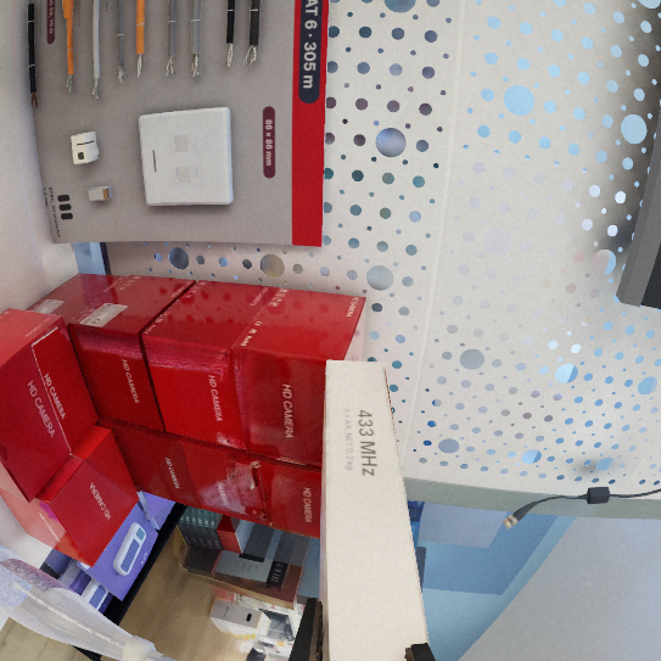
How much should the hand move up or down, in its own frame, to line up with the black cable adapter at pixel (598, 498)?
Down 21 mm.

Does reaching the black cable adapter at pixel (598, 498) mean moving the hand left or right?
Right.

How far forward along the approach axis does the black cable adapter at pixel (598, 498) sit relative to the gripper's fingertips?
Approximately 236 mm.

